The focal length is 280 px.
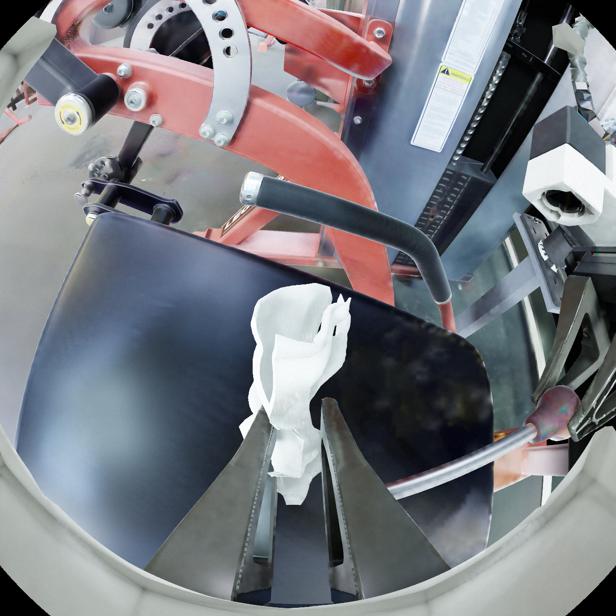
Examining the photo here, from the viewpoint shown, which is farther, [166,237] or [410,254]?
[410,254]

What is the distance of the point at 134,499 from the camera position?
0.138m

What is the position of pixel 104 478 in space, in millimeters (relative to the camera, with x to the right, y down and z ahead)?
(-150, 125, 136)

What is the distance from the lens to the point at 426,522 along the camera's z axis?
0.641 feet

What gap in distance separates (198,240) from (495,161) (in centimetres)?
83.0

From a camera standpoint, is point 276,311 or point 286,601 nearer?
point 276,311

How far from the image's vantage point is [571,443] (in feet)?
0.631

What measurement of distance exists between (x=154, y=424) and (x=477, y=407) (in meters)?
0.338

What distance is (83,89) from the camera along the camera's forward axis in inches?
6.87

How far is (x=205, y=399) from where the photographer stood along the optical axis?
0.189 meters

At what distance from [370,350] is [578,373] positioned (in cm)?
18.1

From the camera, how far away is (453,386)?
10.83 inches

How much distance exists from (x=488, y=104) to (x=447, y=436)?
2.417 feet

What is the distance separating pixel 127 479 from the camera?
143mm

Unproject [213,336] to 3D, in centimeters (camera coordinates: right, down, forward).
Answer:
(-7.5, 2.3, 21.2)

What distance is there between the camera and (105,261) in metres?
0.209

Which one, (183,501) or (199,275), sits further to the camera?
(199,275)

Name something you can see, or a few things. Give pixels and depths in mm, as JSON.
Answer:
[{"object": "black handle", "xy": [435, 282], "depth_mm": 374}, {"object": "selector pin", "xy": [558, 413], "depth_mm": 83}, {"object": "white wipe", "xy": [300, 371], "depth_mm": 57}]
